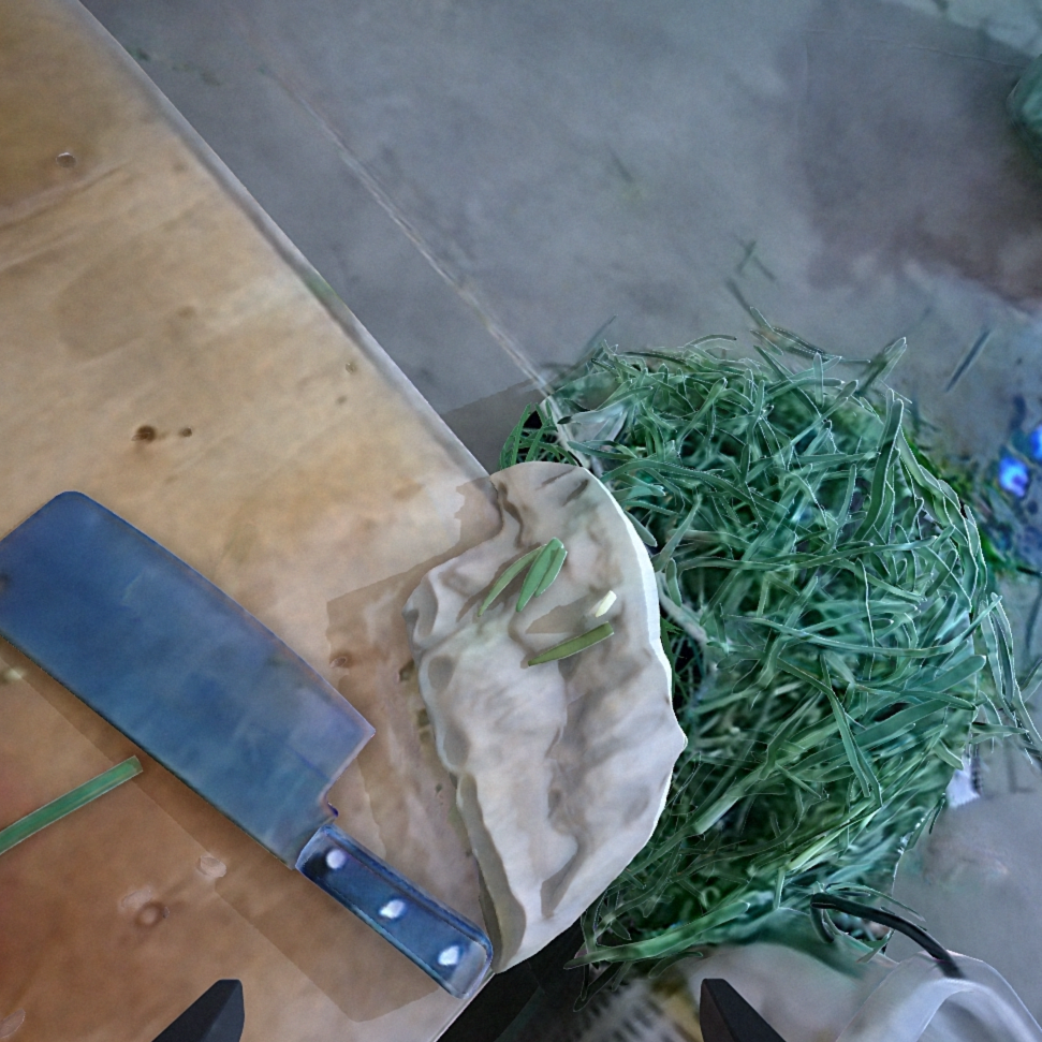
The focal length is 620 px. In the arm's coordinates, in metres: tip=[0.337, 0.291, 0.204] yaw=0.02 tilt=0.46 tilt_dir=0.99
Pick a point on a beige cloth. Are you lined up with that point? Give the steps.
Beige cloth: at (500, 685)
Going straight down, the gripper lands at: (381, 814)
Error right in the image ≈ 0.050 m
Error up in the image ≈ 0.057 m
Image right, in the arm's axes = (cos(yaw), sin(yaw)) = (cos(0.02), sin(0.02)) = (1.000, 0.020)
Image up, in the arm's axes = (-sin(yaw), cos(yaw)) = (-0.020, 1.000)
Move = error right · image right + error up · image up = 0.050 · (1.000, 0.020) + 0.057 · (-0.020, 1.000) = (0.049, 0.058) m
Target = tip + move = (0.337, 0.291) + (0.049, 0.058) = (0.386, 0.349) m
Distance to move = √(0.049² + 0.058²) = 0.076 m
Lined up (within 0.02 m)? 0.076 ≥ 0.02, so no
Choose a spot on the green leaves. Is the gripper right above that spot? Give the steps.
Green leaves: at (826, 643)
Going straight down, the gripper lands at: (381, 814)
Error right in the image ≈ 0.330 m
Error up in the image ≈ 0.085 m
Image right, in the arm's axes = (cos(yaw), sin(yaw)) = (cos(0.02), sin(0.02)) = (1.000, 0.020)
Image up, in the arm's axes = (-sin(yaw), cos(yaw)) = (-0.020, 1.000)
Move = error right · image right + error up · image up = 0.330 · (1.000, 0.020) + 0.085 · (-0.020, 1.000) = (0.328, 0.092) m
Target = tip + move = (0.337, 0.291) + (0.328, 0.092) = (0.665, 0.383) m
Distance to move = √(0.328² + 0.092²) = 0.341 m
Lined up (within 0.02 m)? 0.341 ≥ 0.02, so no
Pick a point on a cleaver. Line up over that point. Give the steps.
Cleaver: at (172, 661)
Going straight down, the gripper lands at: (381, 814)
Error right in the image ≈ -0.092 m
Error up in the image ≈ 0.068 m
Image right, in the arm's axes = (cos(yaw), sin(yaw)) = (cos(0.02), sin(0.02)) = (1.000, 0.020)
Image up, in the arm's axes = (-sin(yaw), cos(yaw)) = (-0.020, 1.000)
Move = error right · image right + error up · image up = -0.092 · (1.000, 0.020) + 0.068 · (-0.020, 1.000) = (-0.093, 0.066) m
Target = tip + move = (0.337, 0.291) + (-0.093, 0.066) = (0.244, 0.357) m
Distance to move = √((-0.093)² + 0.066²) = 0.114 m
Lined up before moving (within 0.02 m)? 0.114 ≥ 0.02, so no
